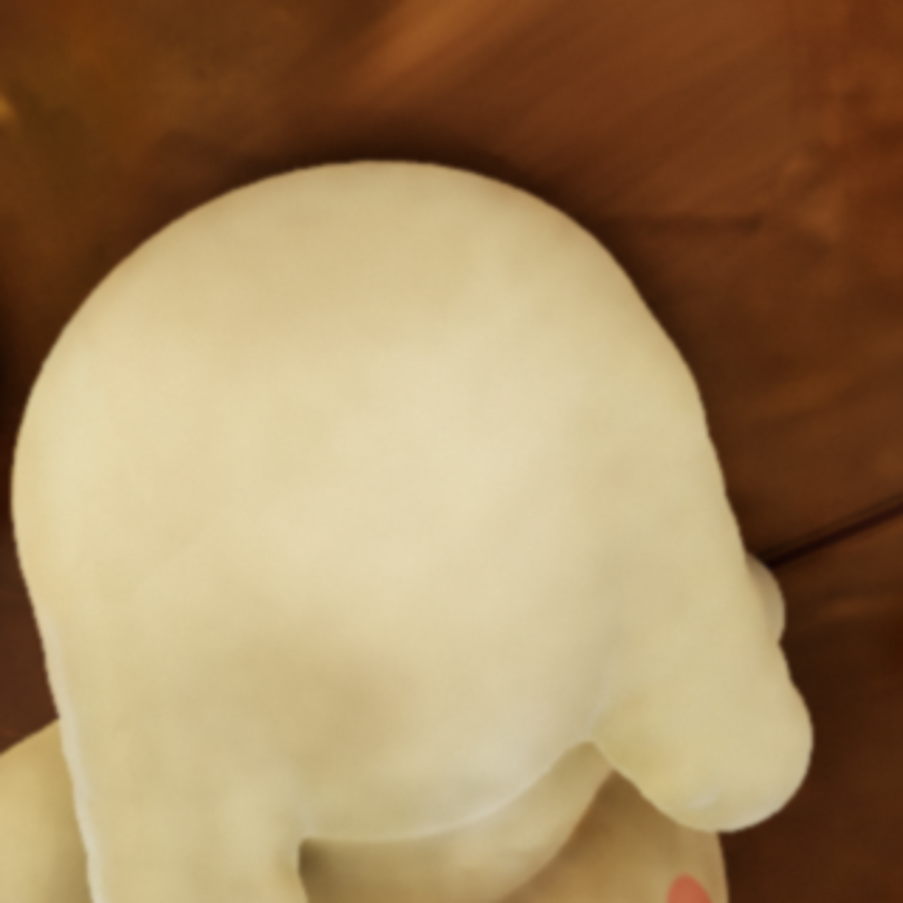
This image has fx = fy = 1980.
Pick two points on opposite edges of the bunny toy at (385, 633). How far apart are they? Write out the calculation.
Real size: about 5.1 cm
Edge pixels: (39, 633), (781, 633)
Size in the image = 781 - 39 = 742 px
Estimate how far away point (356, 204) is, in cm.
12.9
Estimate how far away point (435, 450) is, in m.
0.117
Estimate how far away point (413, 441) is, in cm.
11.7
